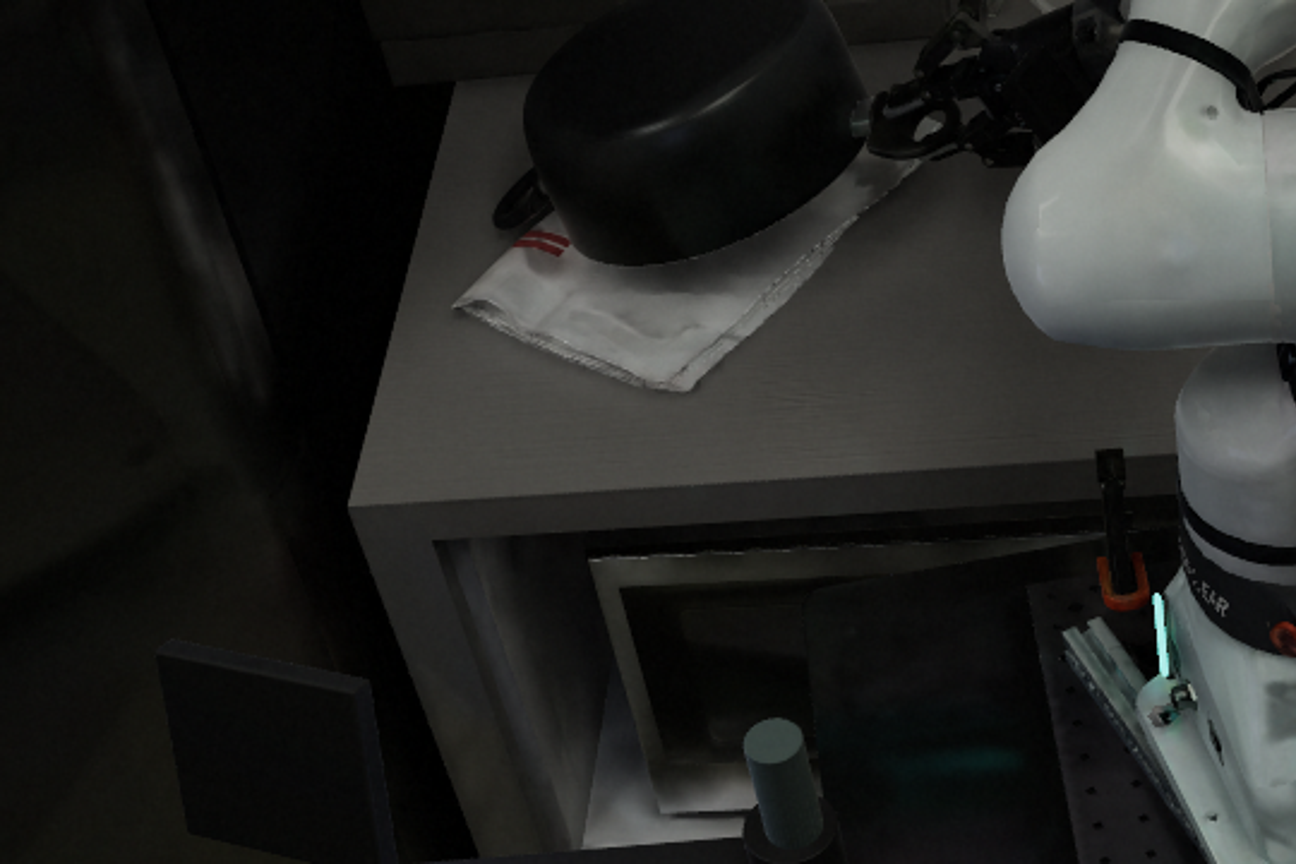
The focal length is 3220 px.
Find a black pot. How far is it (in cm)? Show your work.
Location: (778, 80)
Edges: (526, 133), (957, 133)
Size in the image = 957 - 526 = 431 px
True size ~ 30.4 cm
Distance from the camera = focal length * true size / size in the image = 3220 * 30.4 / 431 = 227.1 cm
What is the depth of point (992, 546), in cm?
227.0
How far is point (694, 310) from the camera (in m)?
2.310
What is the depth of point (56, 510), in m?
2.326
